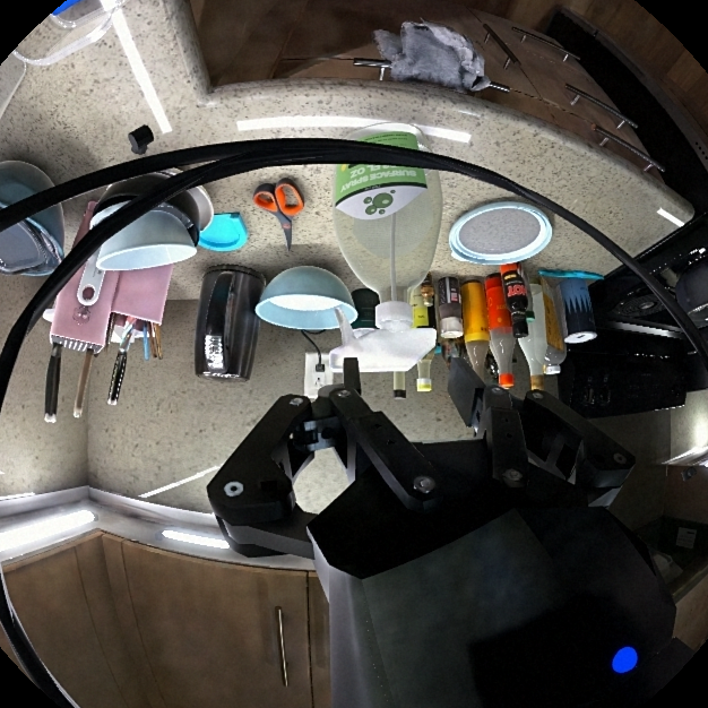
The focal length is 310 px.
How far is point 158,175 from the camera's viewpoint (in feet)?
0.989

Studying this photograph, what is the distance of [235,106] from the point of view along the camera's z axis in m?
0.253

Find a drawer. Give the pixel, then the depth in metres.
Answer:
(511,39), 0.405 metres

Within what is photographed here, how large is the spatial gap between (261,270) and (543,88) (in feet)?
2.275

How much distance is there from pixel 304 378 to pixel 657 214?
858 millimetres

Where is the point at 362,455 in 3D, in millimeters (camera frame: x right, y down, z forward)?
(3, 34, 101)

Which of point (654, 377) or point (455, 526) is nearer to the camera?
point (455, 526)

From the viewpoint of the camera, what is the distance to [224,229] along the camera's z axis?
49.0 cm

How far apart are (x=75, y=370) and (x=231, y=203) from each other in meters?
0.723

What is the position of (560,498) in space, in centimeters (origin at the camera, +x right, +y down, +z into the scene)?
(6.1, 4.2, 7.2)

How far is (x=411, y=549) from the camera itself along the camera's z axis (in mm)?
63

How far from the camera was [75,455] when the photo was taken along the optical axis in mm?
629

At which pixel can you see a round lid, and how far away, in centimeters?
[491, 225], 46.5 centimeters

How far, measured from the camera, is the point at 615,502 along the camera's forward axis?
2.487 ft

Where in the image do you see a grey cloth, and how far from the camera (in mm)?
(426, 65), 254 mm

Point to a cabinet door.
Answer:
[219, 626]

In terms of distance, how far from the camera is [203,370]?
587 millimetres

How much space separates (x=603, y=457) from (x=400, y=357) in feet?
0.599

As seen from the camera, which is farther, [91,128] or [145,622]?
[145,622]

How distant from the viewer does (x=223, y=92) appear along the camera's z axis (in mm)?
234

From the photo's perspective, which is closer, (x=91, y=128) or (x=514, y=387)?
(x=91, y=128)
